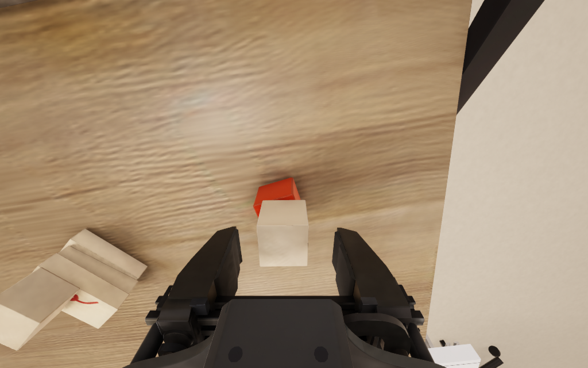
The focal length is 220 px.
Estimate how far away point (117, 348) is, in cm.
26.3
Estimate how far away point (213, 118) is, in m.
0.157
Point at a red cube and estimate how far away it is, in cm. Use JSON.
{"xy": [270, 192], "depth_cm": 16.2}
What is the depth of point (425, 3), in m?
0.131
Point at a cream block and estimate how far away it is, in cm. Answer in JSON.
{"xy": [286, 237], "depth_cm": 12.5}
